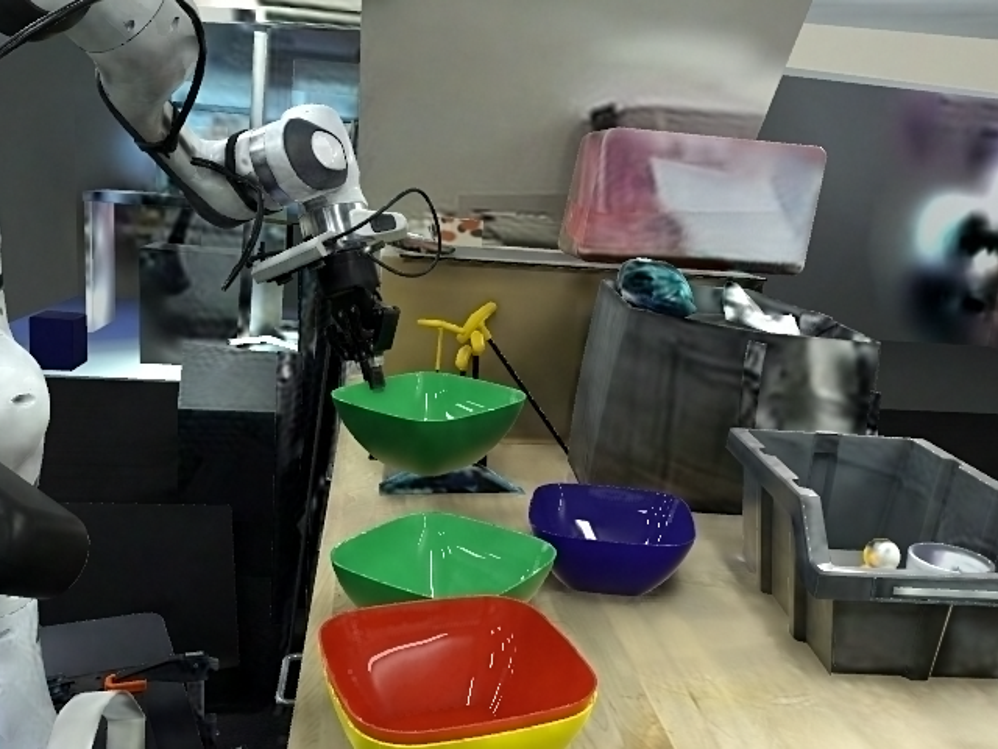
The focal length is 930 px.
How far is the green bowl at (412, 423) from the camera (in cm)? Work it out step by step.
Real size ~ 20.1 cm
Opposite edges: (343, 423), (514, 423)
Apparent size = 514 - 343 = 171 px
Depth = focal length * real size / apparent size = 930 * 20.1 / 171 = 109.3 cm
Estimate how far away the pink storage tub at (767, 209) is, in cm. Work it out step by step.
Real size ~ 47.5 cm
Opposite edges: (569, 191), (815, 214)
Apparent size = sqrt((815 - 569)**2 + (214 - 191)**2) = 247 px
Depth = focal length * real size / apparent size = 930 * 47.5 / 247 = 178.8 cm
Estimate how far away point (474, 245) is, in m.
1.93
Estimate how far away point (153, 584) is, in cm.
280.9
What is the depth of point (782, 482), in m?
0.99
